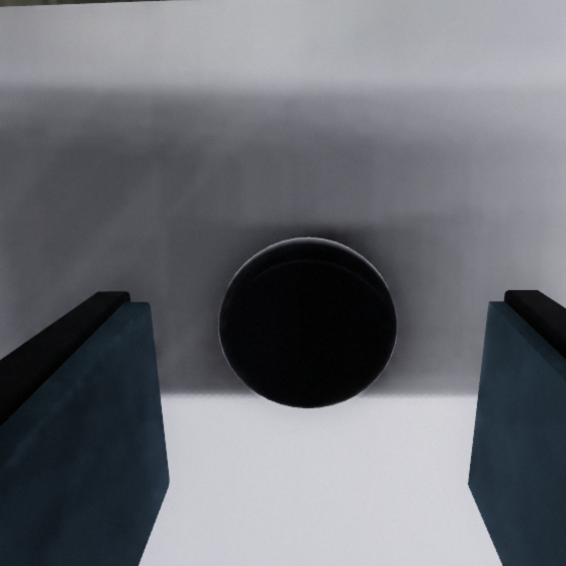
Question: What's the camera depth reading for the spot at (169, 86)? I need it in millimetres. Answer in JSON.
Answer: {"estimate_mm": 86}

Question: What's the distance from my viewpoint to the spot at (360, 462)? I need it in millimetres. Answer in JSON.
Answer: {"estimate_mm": 107}

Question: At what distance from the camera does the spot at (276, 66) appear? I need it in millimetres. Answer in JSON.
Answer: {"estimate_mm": 84}

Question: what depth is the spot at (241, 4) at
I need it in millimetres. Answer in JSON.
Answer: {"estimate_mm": 81}

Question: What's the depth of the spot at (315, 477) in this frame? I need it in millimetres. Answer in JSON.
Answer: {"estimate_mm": 109}

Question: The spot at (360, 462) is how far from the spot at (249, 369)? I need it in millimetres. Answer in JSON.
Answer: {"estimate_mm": 36}

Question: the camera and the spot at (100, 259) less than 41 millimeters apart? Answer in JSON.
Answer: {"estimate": false}

